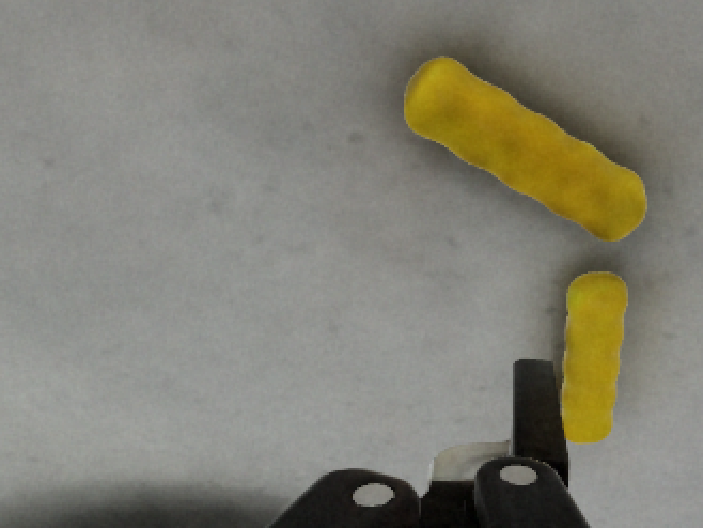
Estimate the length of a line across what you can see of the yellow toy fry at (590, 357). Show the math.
Actual size ≈ 1.2 cm
Endpoints: (564, 356), (619, 359)
Size in the image = √((619 − 564)² + (359 − 356)²) = 55 px
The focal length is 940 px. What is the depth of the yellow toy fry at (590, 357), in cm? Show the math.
Distance from the camera = focal length × actual size / size in the image = 940 × 1.2 / 55 = 20.5 cm
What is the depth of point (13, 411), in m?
0.235
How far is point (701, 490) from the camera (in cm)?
26.3
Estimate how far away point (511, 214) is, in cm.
19.5
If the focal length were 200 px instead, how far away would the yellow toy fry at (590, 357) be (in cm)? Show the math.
Distance from the camera = focal length × actual size / size in the image = 200 × 1.2 / 55 = 4.4 cm
